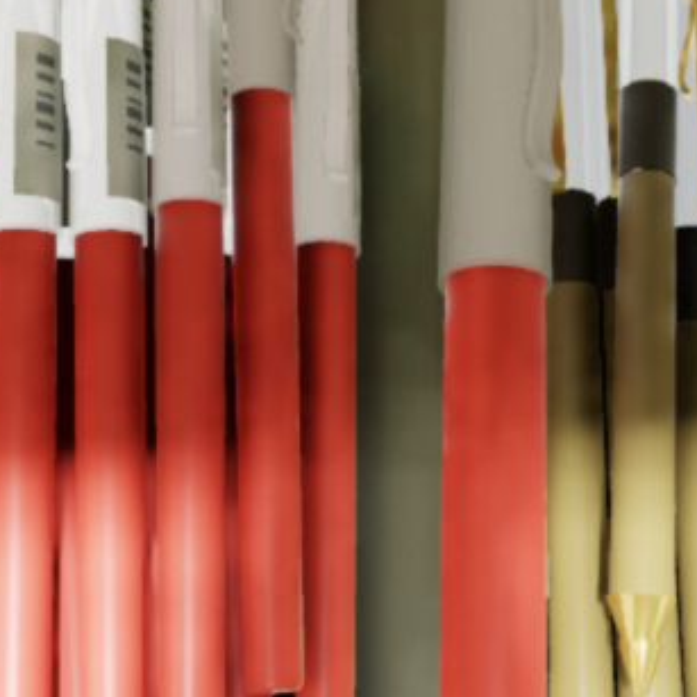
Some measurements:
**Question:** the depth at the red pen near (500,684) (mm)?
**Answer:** 94 mm.

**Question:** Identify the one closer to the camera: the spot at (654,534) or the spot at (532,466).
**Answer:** The spot at (532,466).

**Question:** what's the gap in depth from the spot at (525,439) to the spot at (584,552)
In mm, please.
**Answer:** 59 mm.

